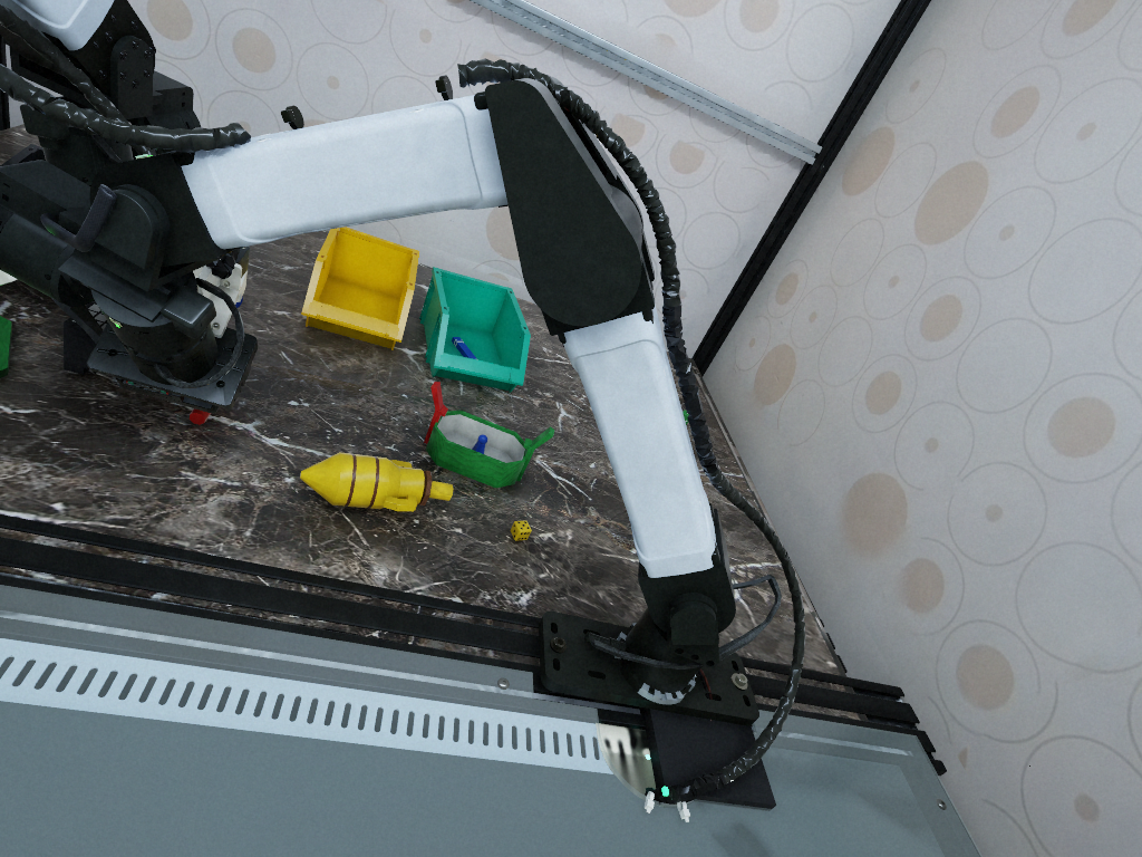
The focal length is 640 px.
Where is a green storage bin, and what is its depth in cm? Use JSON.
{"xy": [453, 314], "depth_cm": 93.3}
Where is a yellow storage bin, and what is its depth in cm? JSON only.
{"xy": [354, 294], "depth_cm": 89.8}
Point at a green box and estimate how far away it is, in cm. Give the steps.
Position in the image: (503, 454)
Edge pixels: (431, 420), (529, 460)
Span in the image = √((529 − 431)² + (460 − 420)²) = 106 px
True span ≈ 11.3 cm
Distance = focal length × true span / span in the image = 640 × 11.3 / 106 = 68.2 cm
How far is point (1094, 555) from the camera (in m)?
0.551
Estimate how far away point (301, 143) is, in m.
0.341
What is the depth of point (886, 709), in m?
0.650
